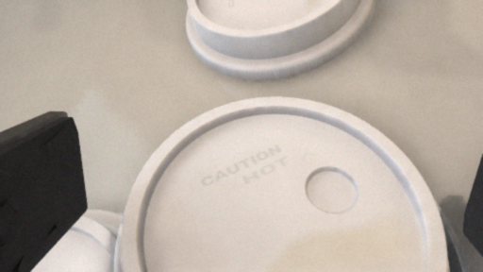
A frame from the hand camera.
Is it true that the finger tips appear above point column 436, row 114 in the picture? no
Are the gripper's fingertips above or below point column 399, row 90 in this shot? below
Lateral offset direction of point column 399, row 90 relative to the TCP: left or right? right
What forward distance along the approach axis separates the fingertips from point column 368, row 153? 2.2 cm
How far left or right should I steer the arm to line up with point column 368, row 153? right: 2.8 cm
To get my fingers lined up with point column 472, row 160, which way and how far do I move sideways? right: 6.3 cm
